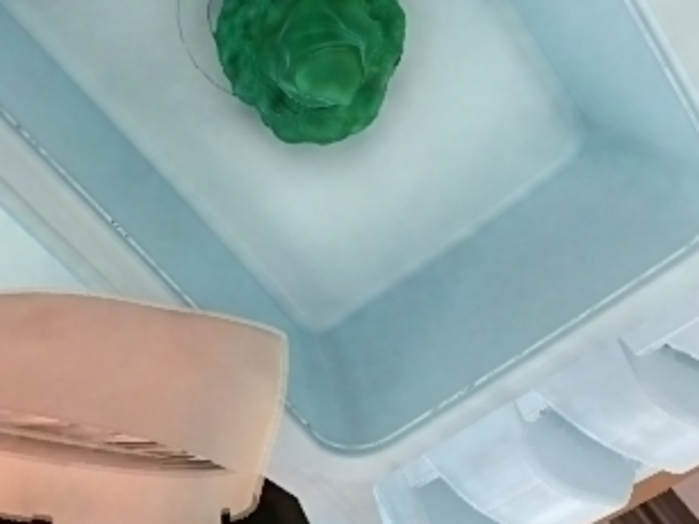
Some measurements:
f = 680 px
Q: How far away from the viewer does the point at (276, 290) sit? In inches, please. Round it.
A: The distance between the lens and the point at (276, 290) is 9 in.
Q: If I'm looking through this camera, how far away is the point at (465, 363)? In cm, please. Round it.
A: From where the picture was taken, the point at (465, 363) is about 20 cm away.
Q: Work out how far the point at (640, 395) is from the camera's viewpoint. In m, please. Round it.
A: In camera coordinates, the point at (640, 395) has a depth of 0.18 m.
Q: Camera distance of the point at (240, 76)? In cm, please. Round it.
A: Measured from the camera, the point at (240, 76) is 17 cm away.
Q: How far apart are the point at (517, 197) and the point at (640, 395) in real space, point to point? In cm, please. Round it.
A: The distance separating the point at (517, 197) and the point at (640, 395) is roughly 7 cm.
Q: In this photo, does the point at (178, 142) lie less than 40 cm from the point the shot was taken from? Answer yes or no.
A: Yes
